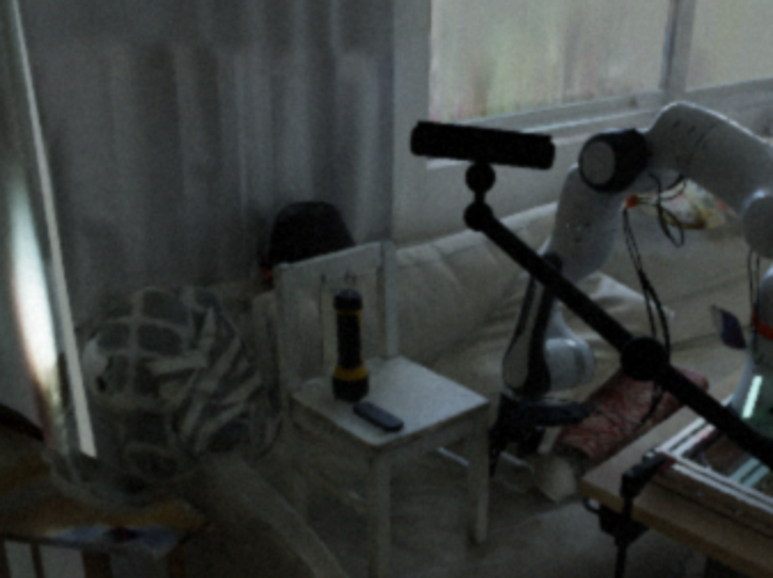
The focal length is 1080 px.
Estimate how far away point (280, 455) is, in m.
2.368
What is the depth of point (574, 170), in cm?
185.9
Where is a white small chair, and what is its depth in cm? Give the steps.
Pixel: (393, 388)
Edges: (282, 420), (488, 408)
Apparent size = √((488 - 282)² + (420 - 408)²) = 206 px
Physical size ≈ 38.9 cm
Depth = focal length × physical size / apparent size = 1080 × 38.9 / 206 = 203.9 cm
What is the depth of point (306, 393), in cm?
200.8
